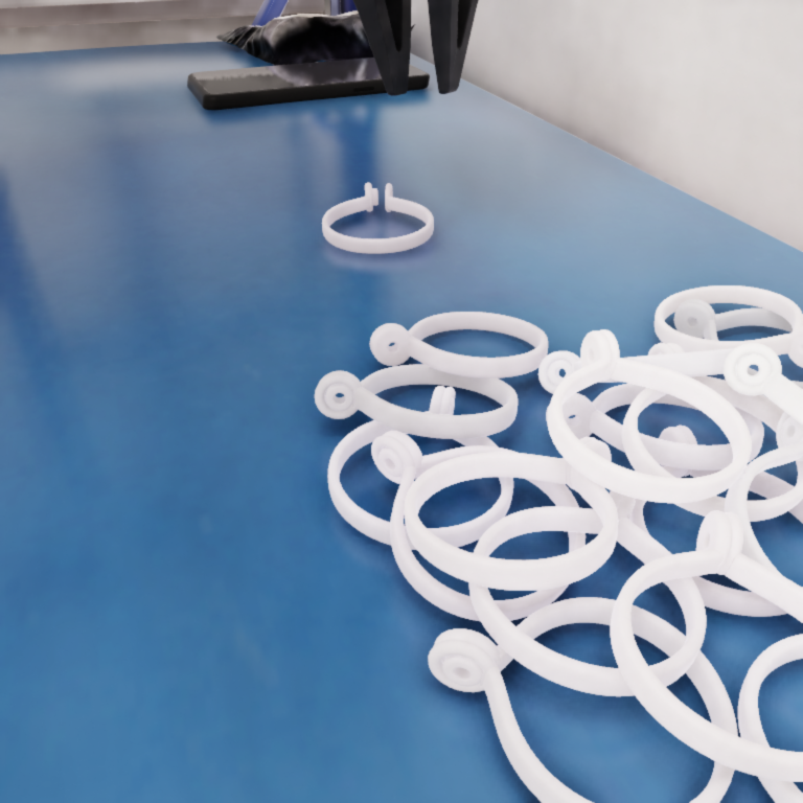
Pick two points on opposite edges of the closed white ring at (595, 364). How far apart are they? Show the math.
Real span ≈ 4.3 cm
Opposite edges: (560, 383), (735, 481)
Span in pixels = sqrt((735 - 560)^2 + (481 - 383)^2) = 201 px
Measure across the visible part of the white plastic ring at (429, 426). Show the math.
Real span ≈ 5.2 cm
Opposite edges: (320, 380), (515, 418)
Span in pixels = sqrt((515 - 320)^2 + (418 - 380)^2) = 199 px
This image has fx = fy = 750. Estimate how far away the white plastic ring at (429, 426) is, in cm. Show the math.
Depth = focal length * real span / span in pixels = 750 * 5.2 / 199 = 19.6 cm
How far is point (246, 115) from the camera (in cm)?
48.6
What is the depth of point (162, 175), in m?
0.39
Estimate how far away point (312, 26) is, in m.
0.61
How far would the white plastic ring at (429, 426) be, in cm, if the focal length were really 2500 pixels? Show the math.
Depth = focal length * real span / span in pixels = 2500 * 5.2 / 199 = 65.3 cm
